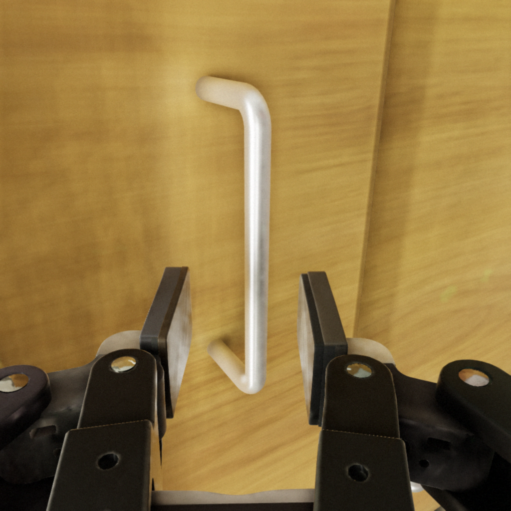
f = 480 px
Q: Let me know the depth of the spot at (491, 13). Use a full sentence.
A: Seen from the camera, the spot at (491, 13) lies at a depth of 22.1 cm.
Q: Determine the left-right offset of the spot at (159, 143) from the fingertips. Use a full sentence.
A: The side-to-side move that centers the gripper on the spot at (159, 143) is 2.7 cm to the left.
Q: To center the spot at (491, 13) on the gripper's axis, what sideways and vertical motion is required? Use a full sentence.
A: The in-plane displacement from the gripper axis to the spot at (491, 13) amounts to 11.1 cm to the right and 7.5 cm up.
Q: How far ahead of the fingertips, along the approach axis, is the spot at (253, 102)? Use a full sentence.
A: The approach depth from the fingertips to the spot at (253, 102) is about 1.3 cm.
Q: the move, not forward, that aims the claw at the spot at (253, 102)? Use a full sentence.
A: The horizontal and vertical correction to target the spot at (253, 102) is 0.3 cm to the right and 5.1 cm up.
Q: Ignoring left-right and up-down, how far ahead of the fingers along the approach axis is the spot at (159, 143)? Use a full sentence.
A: In the pointing direction, the distance still to close between the jaws and the spot at (159, 143) is 3.1 cm.
